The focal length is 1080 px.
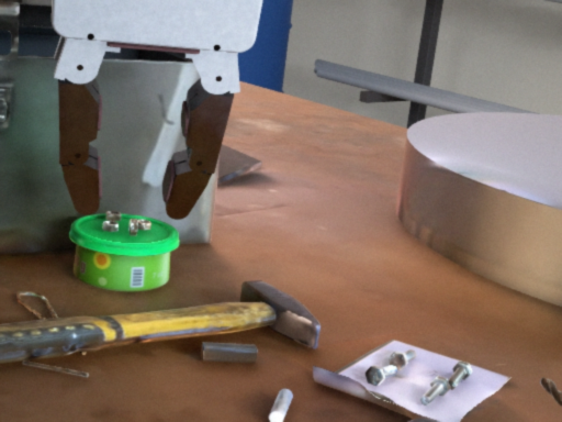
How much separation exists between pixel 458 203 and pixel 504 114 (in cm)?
45.6

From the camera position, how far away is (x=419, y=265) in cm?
111.4

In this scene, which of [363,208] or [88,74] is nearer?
[88,74]

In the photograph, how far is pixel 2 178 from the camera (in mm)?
970

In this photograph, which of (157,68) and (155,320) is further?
(157,68)

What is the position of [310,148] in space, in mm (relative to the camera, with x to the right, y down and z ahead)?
(43, -92, 1604)

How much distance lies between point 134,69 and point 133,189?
0.116 metres

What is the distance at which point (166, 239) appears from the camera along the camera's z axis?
0.947m

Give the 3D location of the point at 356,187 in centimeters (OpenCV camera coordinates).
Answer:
(9.8, -3.1, 140.7)

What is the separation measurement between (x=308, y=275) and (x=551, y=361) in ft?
0.819

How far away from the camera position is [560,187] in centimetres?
112.3

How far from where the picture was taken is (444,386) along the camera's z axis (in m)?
0.798

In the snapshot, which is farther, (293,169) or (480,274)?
(293,169)

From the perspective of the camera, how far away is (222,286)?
0.980 metres

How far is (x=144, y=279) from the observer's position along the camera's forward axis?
938 millimetres

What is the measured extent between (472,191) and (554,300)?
0.141 meters

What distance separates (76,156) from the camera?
874 millimetres

